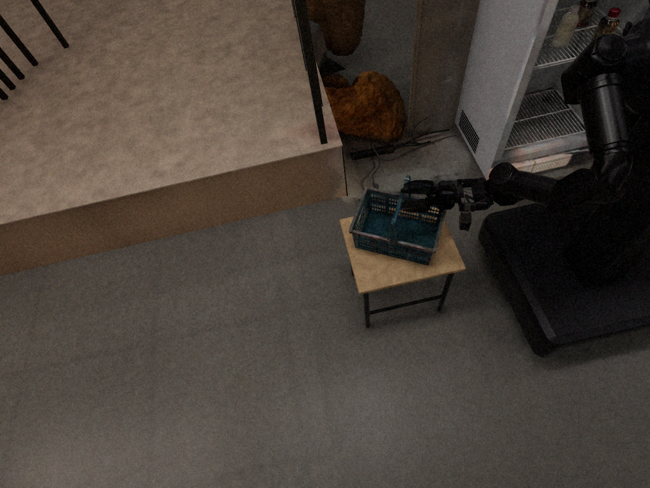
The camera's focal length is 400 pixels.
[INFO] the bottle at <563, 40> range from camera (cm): 160
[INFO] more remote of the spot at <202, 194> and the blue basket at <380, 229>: spot at <202, 194>
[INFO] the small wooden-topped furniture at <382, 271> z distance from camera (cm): 142
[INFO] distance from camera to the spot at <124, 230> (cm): 202
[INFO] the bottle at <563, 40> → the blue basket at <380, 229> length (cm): 105
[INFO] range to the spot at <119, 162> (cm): 194
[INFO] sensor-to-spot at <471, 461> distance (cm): 145
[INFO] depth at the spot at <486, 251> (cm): 174
